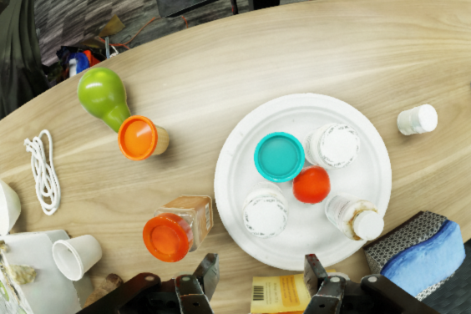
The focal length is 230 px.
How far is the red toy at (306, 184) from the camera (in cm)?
25.4
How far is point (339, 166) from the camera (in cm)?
19.7
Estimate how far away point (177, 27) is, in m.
1.436
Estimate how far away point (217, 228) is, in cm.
27.1
